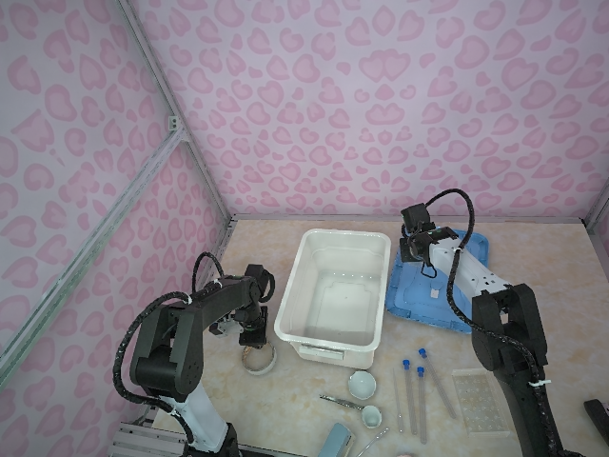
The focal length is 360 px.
What is the true 3D distance from the white crucible located at (370,418) to the white storage box located at (330,310) (cm)?
Looks like 28.8 centimetres.

How far is the test tube located at (413,431) from where the picture was taken (cm)?
Roughly 75.8 centimetres.

Can you tell how far the white crucible located at (370,418) is from the camera (cm)?
Around 79.9 centimetres.

For this image, determine the depth of the white porcelain dish located at (359,387). (Unit: cm)
Close to 84.7 centimetres.

